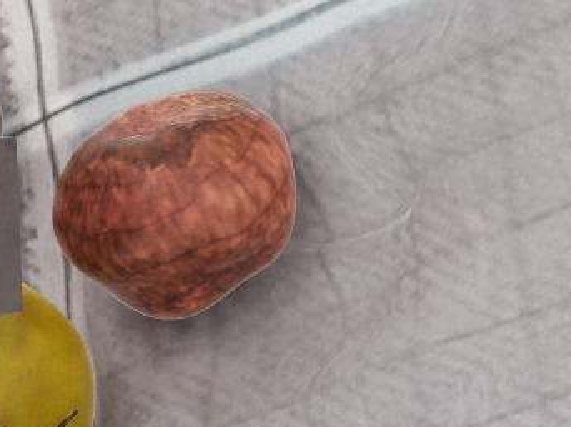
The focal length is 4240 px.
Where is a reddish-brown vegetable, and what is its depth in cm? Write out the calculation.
Location: (207, 163)
Edge pixels: (79, 270), (279, 127)
Size in the image = √((279 − 79)² + (270 − 127)²) = 246 px
Physical size ≈ 3.6 cm
Depth = focal length × physical size ÷ size in the image = 4240 × 3.6 ÷ 246 = 62.0 cm
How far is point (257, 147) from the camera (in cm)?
61.3
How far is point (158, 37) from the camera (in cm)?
66.9
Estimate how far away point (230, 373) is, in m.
0.629
